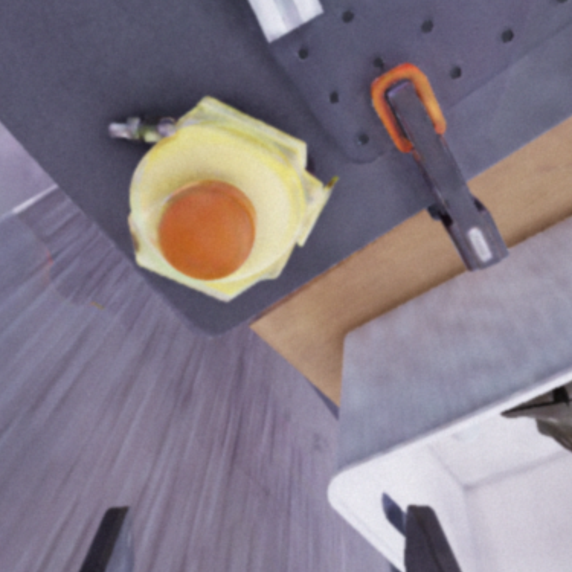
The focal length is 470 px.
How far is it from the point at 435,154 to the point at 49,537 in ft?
1.335

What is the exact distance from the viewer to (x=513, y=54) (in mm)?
210

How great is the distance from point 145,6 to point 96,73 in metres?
0.044

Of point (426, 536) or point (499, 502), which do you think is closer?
point (426, 536)

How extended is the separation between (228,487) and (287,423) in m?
0.249

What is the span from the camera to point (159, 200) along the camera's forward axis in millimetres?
189

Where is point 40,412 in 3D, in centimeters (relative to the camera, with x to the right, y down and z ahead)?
(-22.2, 11.2, 42.7)

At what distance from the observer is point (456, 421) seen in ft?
1.076

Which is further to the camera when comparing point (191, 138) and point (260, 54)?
point (260, 54)

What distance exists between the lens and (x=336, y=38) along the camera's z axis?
210mm

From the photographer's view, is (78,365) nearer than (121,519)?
No

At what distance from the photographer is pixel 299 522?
75.4 centimetres

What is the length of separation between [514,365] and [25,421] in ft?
1.294

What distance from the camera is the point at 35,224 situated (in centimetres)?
51.6

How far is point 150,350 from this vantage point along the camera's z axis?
0.605 meters

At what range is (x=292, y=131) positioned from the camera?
0.803ft

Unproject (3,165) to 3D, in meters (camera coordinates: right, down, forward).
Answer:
(-0.479, -0.206, 0.764)

